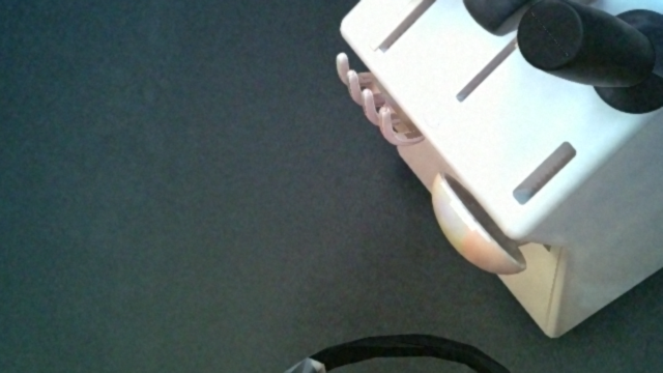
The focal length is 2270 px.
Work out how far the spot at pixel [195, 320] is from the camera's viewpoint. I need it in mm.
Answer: 616 millimetres
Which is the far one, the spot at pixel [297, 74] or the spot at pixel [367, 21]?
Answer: the spot at pixel [297, 74]
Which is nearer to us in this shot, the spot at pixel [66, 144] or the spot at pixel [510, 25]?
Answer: the spot at pixel [510, 25]
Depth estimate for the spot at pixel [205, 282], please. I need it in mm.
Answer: 621 millimetres
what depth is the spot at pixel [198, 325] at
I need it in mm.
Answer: 616 millimetres
